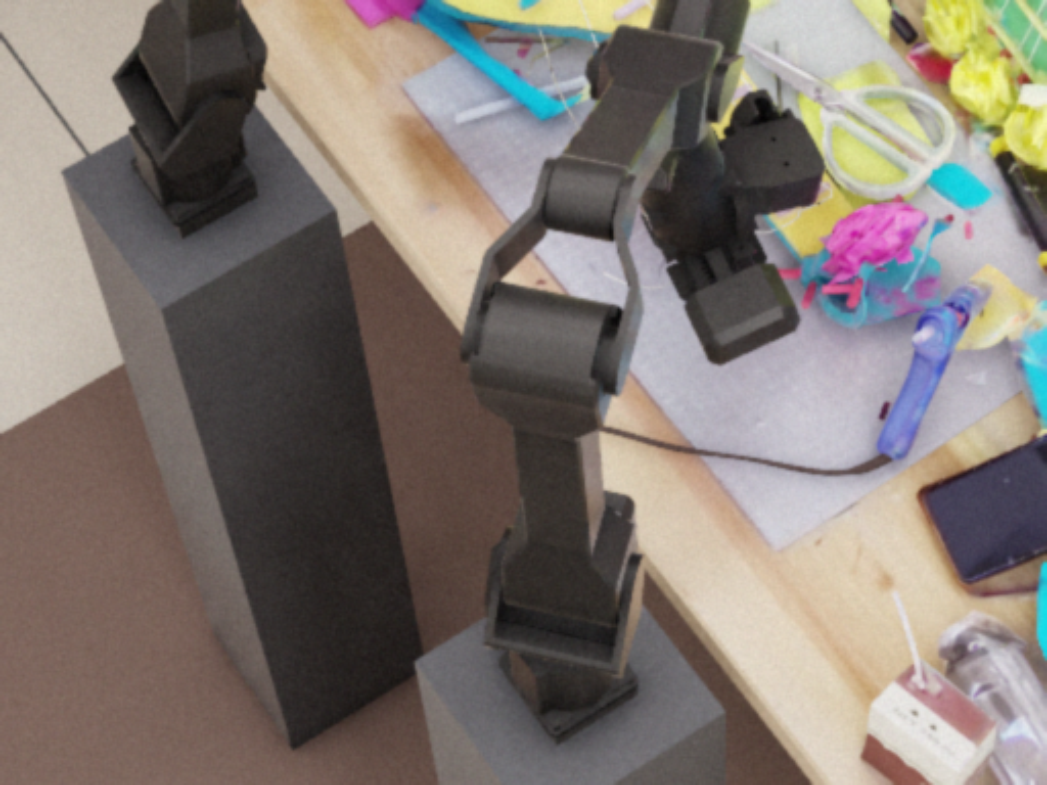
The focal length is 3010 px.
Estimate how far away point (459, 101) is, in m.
2.11
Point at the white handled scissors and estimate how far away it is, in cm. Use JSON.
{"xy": [837, 115], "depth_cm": 206.7}
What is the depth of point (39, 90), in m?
3.06
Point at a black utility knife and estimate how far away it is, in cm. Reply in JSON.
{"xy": [1009, 170], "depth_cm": 203.8}
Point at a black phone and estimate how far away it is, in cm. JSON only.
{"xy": [992, 540], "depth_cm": 189.2}
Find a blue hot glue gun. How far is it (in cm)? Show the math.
Pixel: (935, 352)
Edge pixels: (879, 452), (970, 280)
Apparent span = √((970 − 879)² + (452 − 280)²) = 195 px
Real span ≈ 12.6 cm
Depth = focal length × real span ÷ apparent span = 3010 × 12.6 ÷ 195 = 194.5 cm
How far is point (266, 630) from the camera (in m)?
2.47
